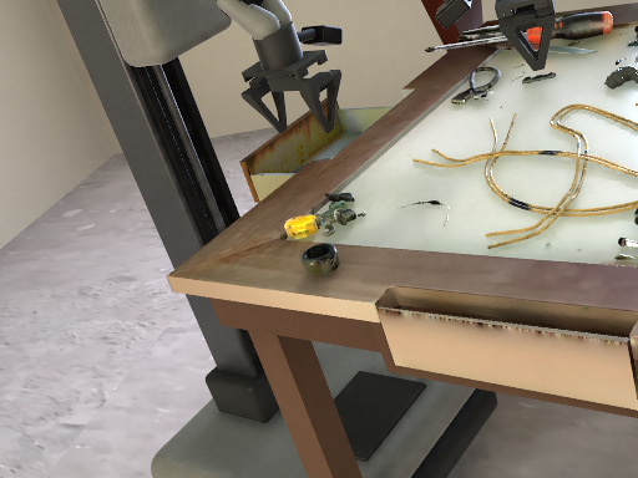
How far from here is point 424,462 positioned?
1.479 meters

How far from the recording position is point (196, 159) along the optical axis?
1399 mm

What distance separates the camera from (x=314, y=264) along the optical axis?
2.668 ft

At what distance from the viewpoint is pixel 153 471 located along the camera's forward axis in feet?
5.173

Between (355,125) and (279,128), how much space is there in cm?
16.9

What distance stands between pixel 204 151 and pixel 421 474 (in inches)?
25.67

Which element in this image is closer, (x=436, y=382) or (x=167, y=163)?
(x=167, y=163)

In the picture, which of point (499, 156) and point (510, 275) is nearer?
point (510, 275)

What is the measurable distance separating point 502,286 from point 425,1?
1.156m

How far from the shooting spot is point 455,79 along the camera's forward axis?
1.211 meters

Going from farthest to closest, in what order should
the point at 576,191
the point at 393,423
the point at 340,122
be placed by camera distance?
the point at 393,423, the point at 340,122, the point at 576,191

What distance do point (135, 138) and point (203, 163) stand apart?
12.0 cm

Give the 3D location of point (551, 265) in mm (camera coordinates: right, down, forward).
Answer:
(192, 22, 715)

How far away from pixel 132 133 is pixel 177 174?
0.316 feet

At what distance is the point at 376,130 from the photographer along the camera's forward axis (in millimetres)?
1126

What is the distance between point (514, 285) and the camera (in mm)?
706

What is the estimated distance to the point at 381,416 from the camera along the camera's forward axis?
147.2 centimetres

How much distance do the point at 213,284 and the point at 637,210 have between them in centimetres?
41.1

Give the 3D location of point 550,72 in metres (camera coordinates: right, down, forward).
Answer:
(0.298, -0.215, 1.118)

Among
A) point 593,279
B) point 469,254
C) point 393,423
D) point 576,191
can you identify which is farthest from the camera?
point 393,423

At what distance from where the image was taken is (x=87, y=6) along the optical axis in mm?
1277

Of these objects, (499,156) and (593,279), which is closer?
(593,279)

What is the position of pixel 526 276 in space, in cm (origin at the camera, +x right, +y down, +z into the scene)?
(17.0, 3.1, 71.1)
